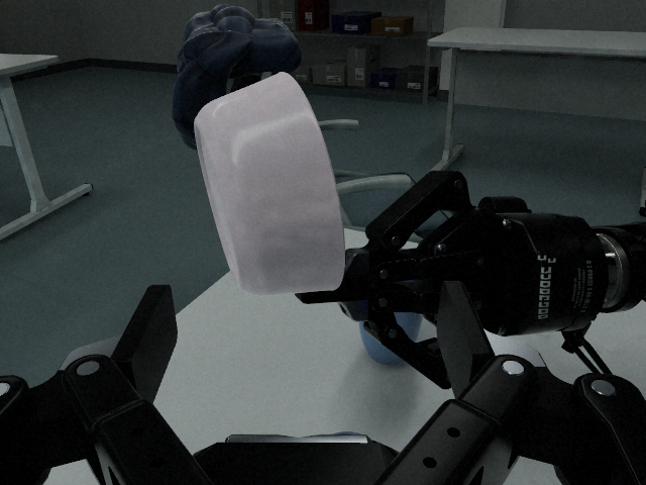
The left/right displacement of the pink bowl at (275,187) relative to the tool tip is 15 mm to the left.
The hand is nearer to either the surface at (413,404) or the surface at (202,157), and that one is the surface at (202,157).
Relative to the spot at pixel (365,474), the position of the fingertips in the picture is higher.
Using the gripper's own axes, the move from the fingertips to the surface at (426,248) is 64 mm to the right, 48 mm down and 116 mm forward.
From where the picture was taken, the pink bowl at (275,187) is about 227 mm away.
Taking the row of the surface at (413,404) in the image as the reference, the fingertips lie above it.
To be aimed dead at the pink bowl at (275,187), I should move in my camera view up.
